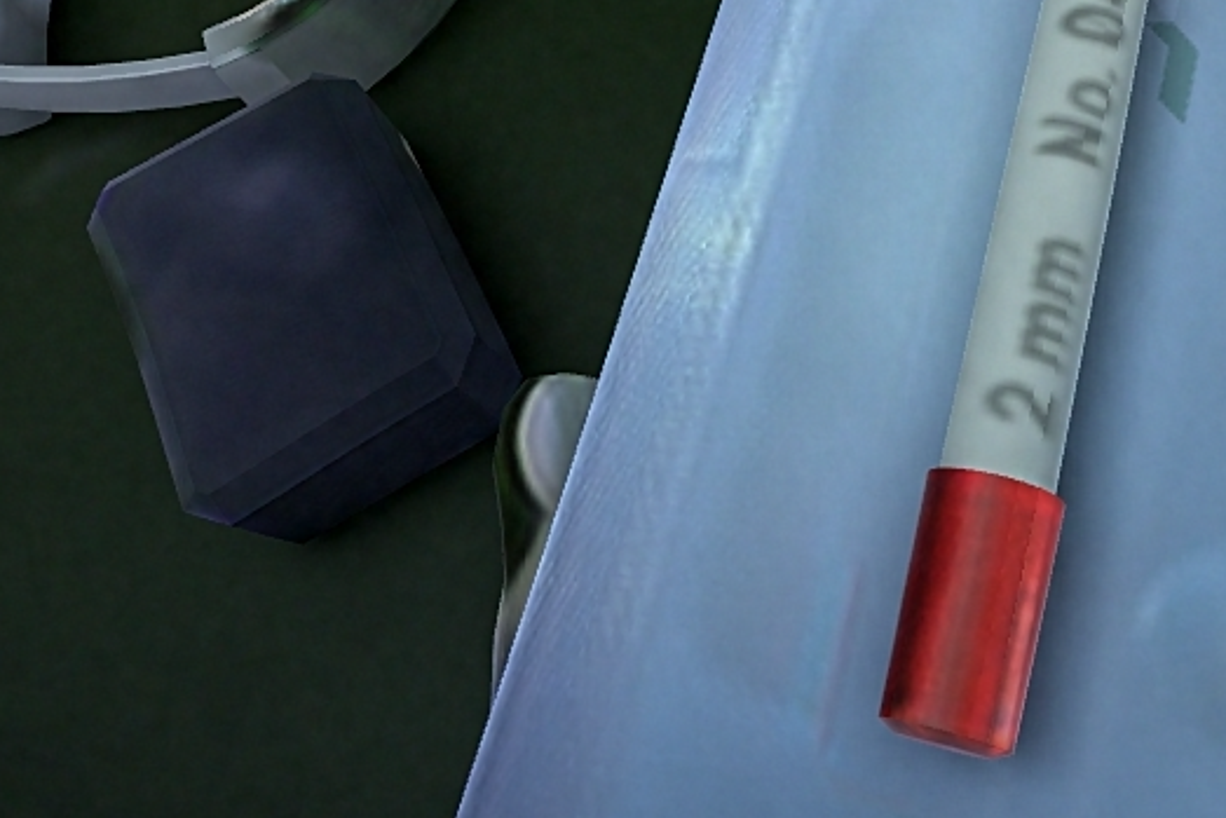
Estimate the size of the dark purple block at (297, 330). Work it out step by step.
Physical span ~ 15.8 cm
Opposite edges: (194, 133), (384, 496)
Apparent span = sqrt((384 - 194)**2 + (496 - 133)**2) = 410 px
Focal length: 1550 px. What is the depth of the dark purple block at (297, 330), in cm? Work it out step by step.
Distance from the camera = focal length * physical span / apparent span = 1550 * 15.8 / 410 = 59.7 cm
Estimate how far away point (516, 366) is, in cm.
60.8
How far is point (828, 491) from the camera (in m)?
0.242
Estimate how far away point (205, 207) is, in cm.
58.8
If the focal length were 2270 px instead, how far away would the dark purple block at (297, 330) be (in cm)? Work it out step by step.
Distance from the camera = focal length * physical span / apparent span = 2270 * 15.8 / 410 = 87.5 cm
